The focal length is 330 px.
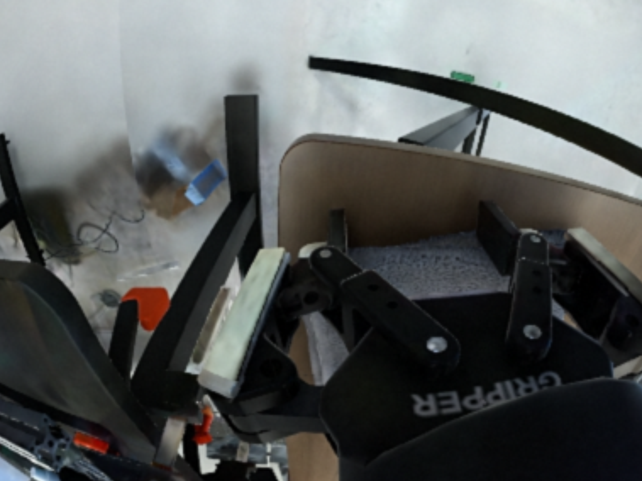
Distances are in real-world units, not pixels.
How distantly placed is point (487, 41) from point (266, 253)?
0.864m

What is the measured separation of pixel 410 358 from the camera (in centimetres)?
7.2

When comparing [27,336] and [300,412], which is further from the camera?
[27,336]

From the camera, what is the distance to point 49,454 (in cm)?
17.8

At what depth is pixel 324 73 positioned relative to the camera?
752 mm

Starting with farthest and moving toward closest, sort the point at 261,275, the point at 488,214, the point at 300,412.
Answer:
the point at 488,214 > the point at 261,275 > the point at 300,412

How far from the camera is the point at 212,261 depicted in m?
0.588

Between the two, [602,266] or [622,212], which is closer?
[602,266]

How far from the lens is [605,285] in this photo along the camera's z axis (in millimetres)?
84

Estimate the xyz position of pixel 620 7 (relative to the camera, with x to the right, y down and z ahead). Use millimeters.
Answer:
(850, -707, 510)

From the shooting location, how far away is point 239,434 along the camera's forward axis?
8.0cm

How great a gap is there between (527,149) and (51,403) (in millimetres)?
1103

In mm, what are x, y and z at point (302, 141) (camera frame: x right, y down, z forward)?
(-9, -46, 151)

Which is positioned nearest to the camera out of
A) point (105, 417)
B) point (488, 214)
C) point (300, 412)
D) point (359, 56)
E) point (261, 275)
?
point (300, 412)

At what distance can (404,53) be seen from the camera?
70.9cm

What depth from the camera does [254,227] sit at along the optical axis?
2.986ft

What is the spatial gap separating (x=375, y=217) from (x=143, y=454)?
0.288 meters

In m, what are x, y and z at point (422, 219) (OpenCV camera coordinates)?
(0.053, -0.011, 0.167)

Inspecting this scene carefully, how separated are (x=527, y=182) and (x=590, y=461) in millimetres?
158

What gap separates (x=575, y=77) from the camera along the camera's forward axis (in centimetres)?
66.5

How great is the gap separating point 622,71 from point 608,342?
1.125 metres

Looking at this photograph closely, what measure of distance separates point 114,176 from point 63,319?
98.5 centimetres
